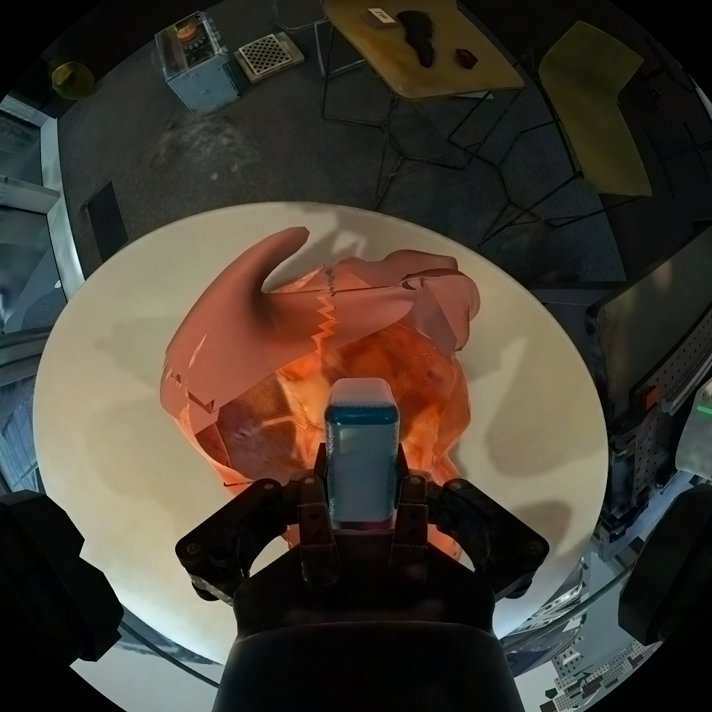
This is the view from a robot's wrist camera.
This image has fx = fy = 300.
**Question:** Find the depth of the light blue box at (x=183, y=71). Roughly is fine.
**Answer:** Approx. 0.69 m.

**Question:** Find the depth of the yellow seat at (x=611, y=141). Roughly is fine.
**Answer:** Approx. 0.52 m.

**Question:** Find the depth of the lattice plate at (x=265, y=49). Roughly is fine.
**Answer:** Approx. 0.94 m.

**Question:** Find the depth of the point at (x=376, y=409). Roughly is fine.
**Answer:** Approx. 0.14 m.

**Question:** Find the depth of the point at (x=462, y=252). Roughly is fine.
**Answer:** Approx. 0.22 m.

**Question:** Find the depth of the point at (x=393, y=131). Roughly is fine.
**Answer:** Approx. 1.13 m.

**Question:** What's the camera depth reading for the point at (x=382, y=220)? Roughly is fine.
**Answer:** Approx. 0.22 m.

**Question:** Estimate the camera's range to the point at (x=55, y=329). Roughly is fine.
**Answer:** Approx. 0.23 m.

